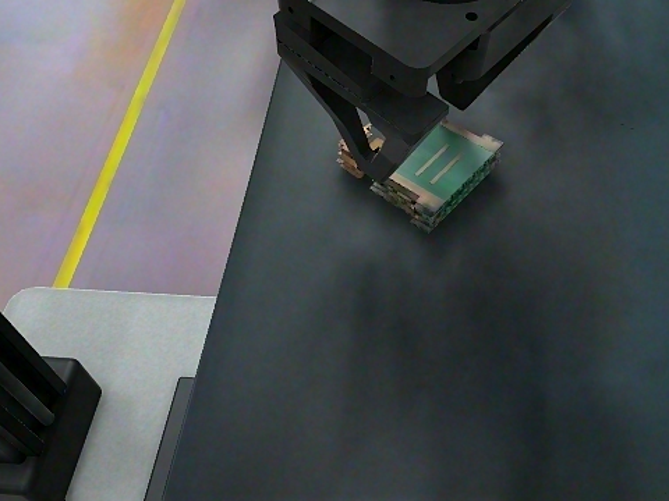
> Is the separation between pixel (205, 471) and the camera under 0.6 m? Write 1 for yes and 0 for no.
1
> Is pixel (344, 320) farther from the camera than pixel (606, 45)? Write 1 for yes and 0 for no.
0
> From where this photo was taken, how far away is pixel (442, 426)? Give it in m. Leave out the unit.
0.276
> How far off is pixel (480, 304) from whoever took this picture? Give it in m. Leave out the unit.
0.306
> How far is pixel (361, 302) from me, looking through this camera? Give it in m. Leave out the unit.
0.313
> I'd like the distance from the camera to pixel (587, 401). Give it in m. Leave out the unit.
0.276
